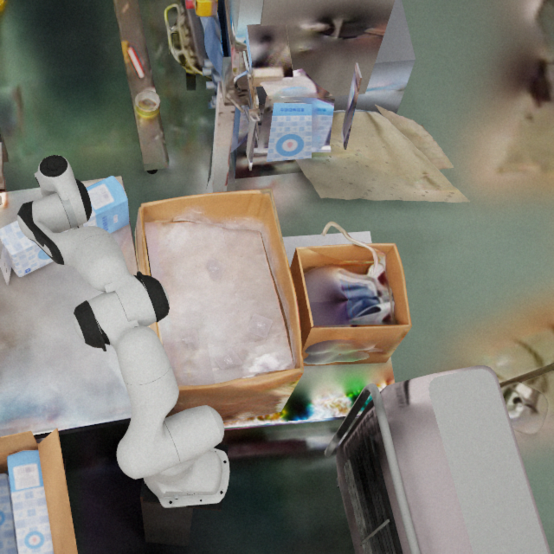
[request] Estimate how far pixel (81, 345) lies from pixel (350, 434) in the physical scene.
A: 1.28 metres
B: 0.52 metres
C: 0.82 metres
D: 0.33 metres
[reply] C: 0.82 metres
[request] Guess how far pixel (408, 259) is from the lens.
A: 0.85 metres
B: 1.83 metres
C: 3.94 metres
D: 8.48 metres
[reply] C: 3.94 metres
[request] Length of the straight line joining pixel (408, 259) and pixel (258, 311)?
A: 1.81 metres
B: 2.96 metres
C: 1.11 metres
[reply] C: 1.11 metres
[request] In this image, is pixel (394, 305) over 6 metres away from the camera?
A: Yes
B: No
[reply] B: No
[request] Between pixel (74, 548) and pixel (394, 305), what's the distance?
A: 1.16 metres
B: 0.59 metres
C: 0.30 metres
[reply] A: 1.16 metres
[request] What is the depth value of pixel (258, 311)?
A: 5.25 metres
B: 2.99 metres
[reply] B: 2.99 metres
